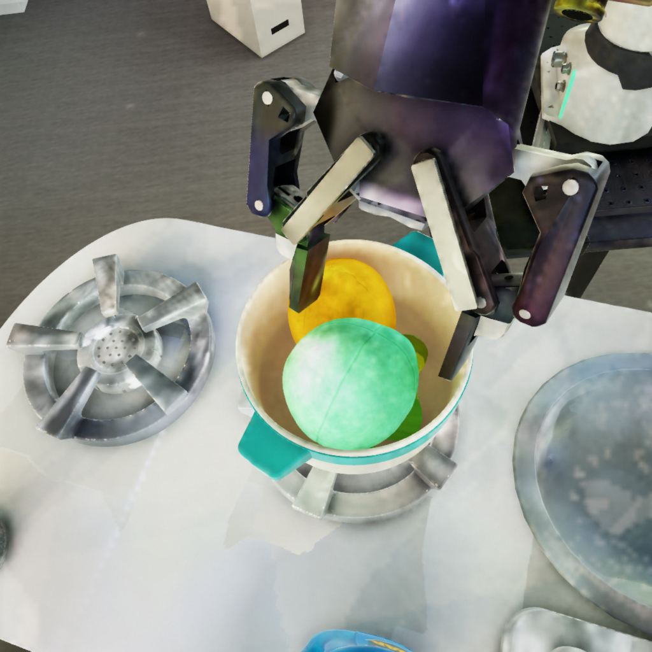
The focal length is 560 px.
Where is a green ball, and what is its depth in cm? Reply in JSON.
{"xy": [357, 379], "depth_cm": 24.4}
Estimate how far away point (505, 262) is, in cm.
23.4
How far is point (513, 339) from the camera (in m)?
0.380
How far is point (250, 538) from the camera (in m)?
0.331
